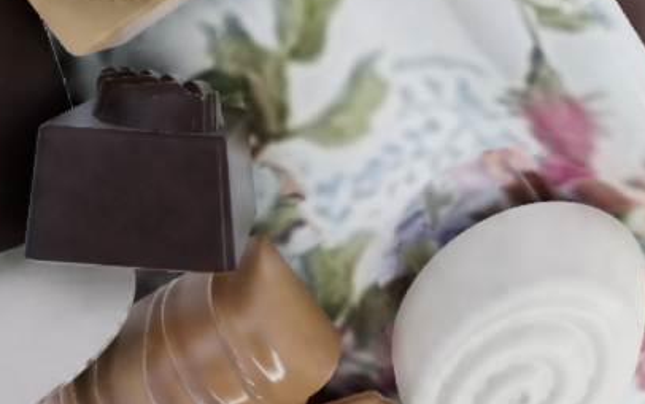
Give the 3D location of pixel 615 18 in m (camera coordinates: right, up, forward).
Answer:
(0.029, 0.018, 0.077)

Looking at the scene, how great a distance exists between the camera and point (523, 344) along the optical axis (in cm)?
8.6

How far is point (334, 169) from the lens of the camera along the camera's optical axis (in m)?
0.10

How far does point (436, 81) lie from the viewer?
0.09m

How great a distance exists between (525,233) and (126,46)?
0.05 m

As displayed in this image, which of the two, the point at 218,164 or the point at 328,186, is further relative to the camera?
the point at 328,186

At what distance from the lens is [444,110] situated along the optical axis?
3.69 inches

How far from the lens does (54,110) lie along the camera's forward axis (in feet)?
0.29

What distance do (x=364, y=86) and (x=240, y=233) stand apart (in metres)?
0.02

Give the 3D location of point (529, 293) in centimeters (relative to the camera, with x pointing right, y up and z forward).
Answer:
(2.3, -1.0, 8.5)

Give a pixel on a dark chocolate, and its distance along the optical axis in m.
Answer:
[170,172], 0.077 m

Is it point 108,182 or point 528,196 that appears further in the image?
point 528,196

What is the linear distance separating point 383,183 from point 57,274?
4.1 centimetres

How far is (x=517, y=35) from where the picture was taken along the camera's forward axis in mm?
83

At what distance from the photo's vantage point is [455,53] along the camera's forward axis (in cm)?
8.9

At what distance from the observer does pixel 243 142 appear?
0.09m

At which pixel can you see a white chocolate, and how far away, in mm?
[521, 310], 85 mm

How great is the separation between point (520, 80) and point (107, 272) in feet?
0.18
